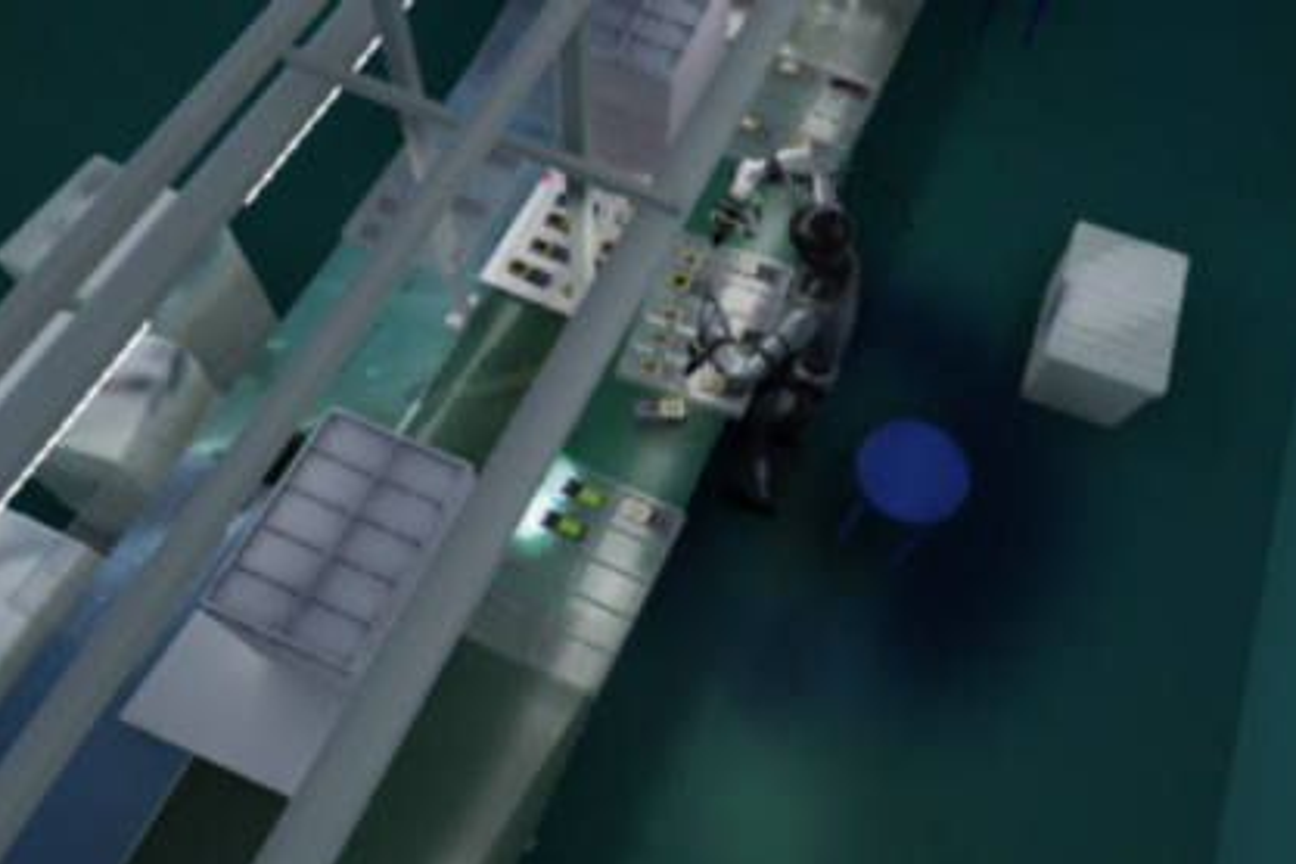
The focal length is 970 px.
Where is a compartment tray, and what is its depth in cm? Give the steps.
Location: (383, 517)
Opposite edges: (274, 643), (397, 432)
Size in pixels = sqrt((397 - 274)^2 + (643 - 432)^2) = 244 px
Physical size ≈ 48.7 cm
Distance = focal length * physical size / size in pixels = 970 * 48.7 / 244 = 193.6 cm
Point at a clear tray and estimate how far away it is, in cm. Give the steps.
Location: (542, 573)
Opposite edges: (528, 666), (619, 485)
Size in pixels = sqrt((619 - 528)^2 + (666 - 485)^2) = 203 px
Physical size ≈ 48.9 cm
Distance = focal length * physical size / size in pixels = 970 * 48.9 / 203 = 233.7 cm
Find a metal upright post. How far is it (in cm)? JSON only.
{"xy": [579, 82], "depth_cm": 164.7}
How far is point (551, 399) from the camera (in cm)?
162.1
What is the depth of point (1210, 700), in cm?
304.3
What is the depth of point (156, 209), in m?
2.67
